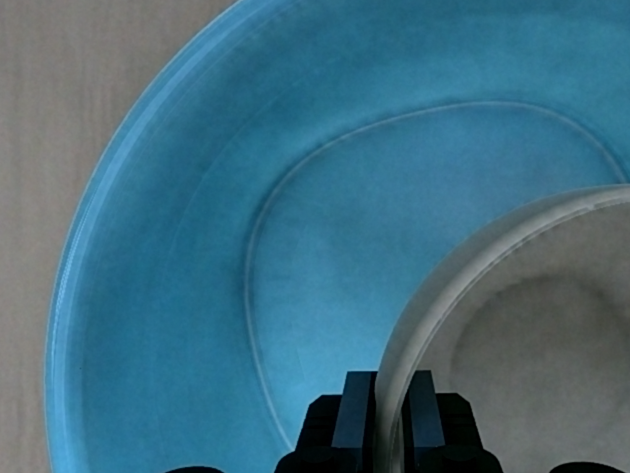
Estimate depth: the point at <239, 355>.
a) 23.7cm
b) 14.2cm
a
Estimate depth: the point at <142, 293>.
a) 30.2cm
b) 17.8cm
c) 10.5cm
b
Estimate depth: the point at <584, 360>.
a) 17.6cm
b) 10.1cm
a
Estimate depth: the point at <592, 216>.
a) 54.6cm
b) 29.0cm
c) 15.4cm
c
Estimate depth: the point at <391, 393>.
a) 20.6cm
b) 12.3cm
b
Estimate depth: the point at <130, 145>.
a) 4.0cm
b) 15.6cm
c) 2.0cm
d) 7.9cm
b
